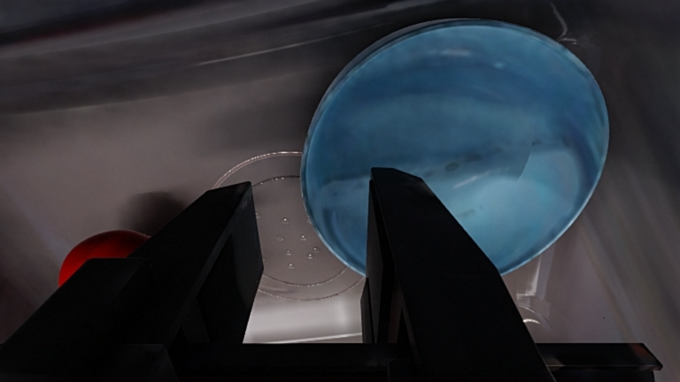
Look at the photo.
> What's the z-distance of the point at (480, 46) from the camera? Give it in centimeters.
8.7
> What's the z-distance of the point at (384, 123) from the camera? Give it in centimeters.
10.7
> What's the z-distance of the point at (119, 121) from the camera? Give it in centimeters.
11.1
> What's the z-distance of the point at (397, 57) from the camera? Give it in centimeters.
9.0
